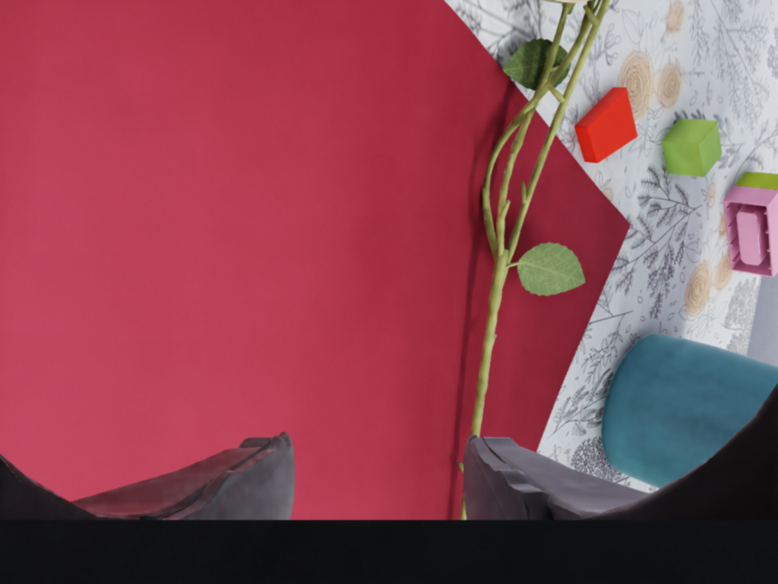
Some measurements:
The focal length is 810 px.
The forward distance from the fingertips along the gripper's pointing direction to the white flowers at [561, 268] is 0.226 meters.
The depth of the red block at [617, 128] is 0.443 meters.
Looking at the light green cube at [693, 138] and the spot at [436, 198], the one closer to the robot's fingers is the spot at [436, 198].
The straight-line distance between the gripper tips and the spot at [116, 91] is 0.164 meters.
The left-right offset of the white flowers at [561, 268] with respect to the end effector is 0.087 meters right.
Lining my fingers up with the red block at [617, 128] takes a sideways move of 0.128 meters right.
